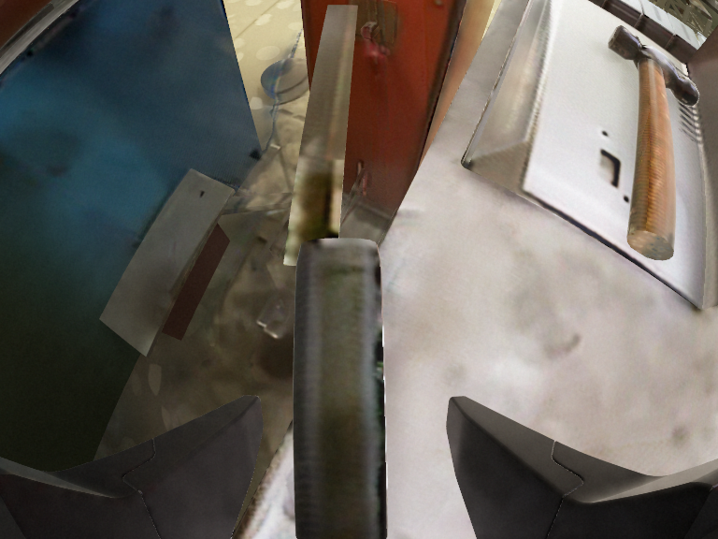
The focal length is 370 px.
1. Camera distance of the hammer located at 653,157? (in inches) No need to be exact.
From where the picture was taken, the hammer located at 653,157 is about 6 inches away.
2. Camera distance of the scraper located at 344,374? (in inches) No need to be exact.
From where the picture was taken, the scraper located at 344,374 is about 5 inches away.
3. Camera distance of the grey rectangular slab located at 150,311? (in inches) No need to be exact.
From where the picture was taken, the grey rectangular slab located at 150,311 is about 26 inches away.
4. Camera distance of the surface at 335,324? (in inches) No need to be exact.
From where the picture was taken, the surface at 335,324 is about 5 inches away.
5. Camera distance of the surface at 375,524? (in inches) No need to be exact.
From where the picture was taken, the surface at 375,524 is about 4 inches away.
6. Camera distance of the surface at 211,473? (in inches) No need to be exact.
From where the picture was taken, the surface at 211,473 is about 2 inches away.
